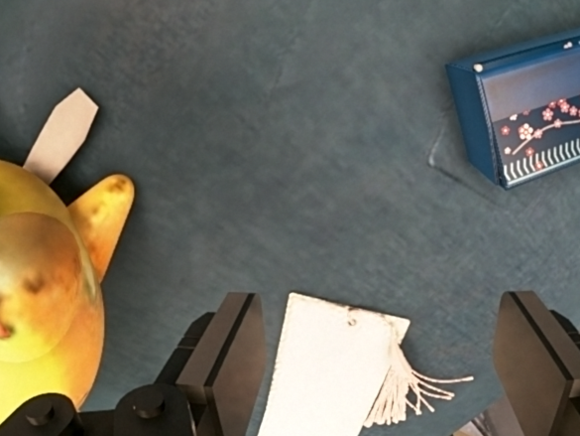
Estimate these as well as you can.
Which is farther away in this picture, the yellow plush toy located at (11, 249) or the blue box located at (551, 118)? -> the blue box
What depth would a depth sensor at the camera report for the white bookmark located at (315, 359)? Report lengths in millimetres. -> 246 mm
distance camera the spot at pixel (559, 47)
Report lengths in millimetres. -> 141 mm
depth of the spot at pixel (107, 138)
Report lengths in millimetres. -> 192 mm
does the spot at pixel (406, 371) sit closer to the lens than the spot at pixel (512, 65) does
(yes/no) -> no
